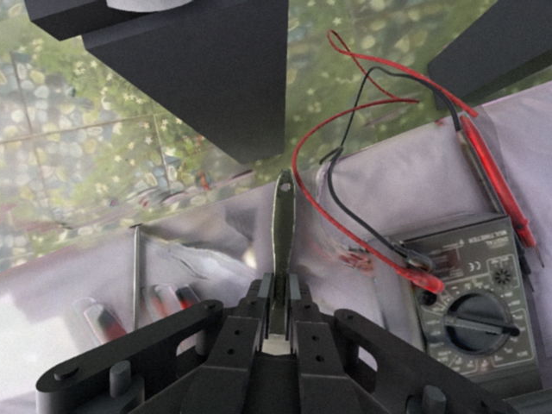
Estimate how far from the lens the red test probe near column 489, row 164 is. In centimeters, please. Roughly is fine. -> ~14 cm
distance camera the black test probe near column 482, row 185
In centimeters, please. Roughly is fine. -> ~14 cm
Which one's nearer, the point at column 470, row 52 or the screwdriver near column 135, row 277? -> The screwdriver near column 135, row 277
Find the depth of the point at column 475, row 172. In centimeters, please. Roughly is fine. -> ~14 cm
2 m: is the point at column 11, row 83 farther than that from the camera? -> No
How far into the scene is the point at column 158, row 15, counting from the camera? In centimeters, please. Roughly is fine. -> ~15 cm
